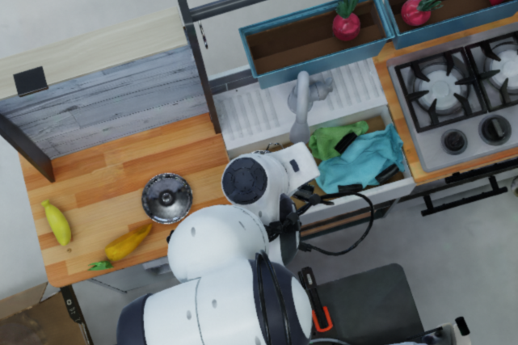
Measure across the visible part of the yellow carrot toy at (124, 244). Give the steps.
Physical size ~ 9.9 cm
Endpoints: (106, 256), (151, 228)
Size in the image = sqrt((151 - 106)**2 + (256 - 228)**2) = 53 px
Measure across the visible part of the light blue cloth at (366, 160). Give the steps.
Physical size ~ 18.2 cm
Endpoints: (316, 181), (401, 147)
Size in the image = sqrt((401 - 316)**2 + (181 - 147)**2) = 92 px
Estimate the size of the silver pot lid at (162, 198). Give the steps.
Physical size ~ 9.9 cm
Endpoints: (141, 198), (192, 198)
Size in the image = 192 - 141 = 51 px
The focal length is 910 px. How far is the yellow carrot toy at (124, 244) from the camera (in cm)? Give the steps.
Distance = focal length * physical size / size in the image = 910 * 9.9 / 53 = 170.0 cm
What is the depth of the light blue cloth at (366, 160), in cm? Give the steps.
Distance = focal length * physical size / size in the image = 910 * 18.2 / 92 = 180.0 cm
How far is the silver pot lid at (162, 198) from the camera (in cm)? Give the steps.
Distance = focal length * physical size / size in the image = 910 * 9.9 / 51 = 176.6 cm
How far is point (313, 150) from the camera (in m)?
1.781
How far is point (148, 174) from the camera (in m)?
1.754
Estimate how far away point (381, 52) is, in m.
1.778
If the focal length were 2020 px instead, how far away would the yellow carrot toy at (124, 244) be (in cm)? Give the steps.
Distance = focal length * physical size / size in the image = 2020 * 9.9 / 53 = 377.3 cm
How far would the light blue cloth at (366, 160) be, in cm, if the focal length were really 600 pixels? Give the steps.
Distance = focal length * physical size / size in the image = 600 * 18.2 / 92 = 118.7 cm
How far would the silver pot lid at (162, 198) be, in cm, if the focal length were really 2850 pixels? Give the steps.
Distance = focal length * physical size / size in the image = 2850 * 9.9 / 51 = 553.2 cm
